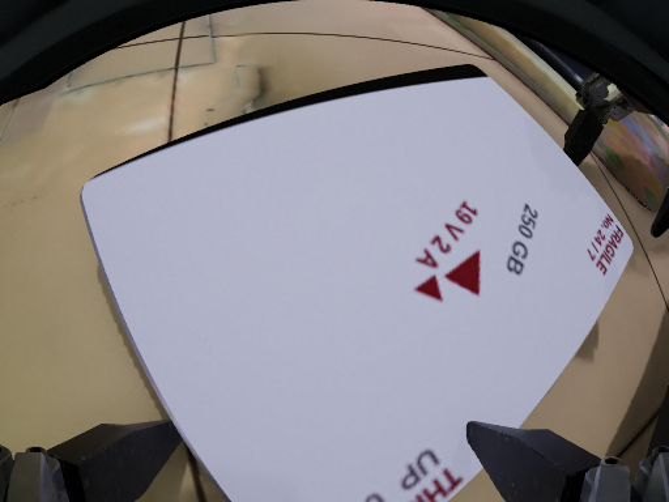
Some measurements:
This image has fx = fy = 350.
how much do we translate the arm in the plane at right angles to the fingers to target point (626, 241)
(in centimeters) Format: JSON Positive means left and down.

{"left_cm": -20.0, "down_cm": -7.9}

To point directly at point (359, 102), which way does the arm need to shift in the wrist camera view, upward or downward? Format: JSON

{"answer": "up"}

State the gripper-frame displacement from the fingertips to point (252, 133). (in centimeters) Format: JSON Count left and down and forward as positive.

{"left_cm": 3.3, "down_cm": -12.0, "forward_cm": 1.1}

Which way should the end effector shift to line up with point (359, 102), left or right? Format: JSON

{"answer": "right"}

Tell me how much farther the gripper must advance to line up with point (359, 102). (in centimeters) Format: JSON

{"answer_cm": 3.0}

How far ahead of your fingertips is point (626, 241), counting only the way the gripper faces? (in centimeters) Format: JSON

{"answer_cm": 4.6}

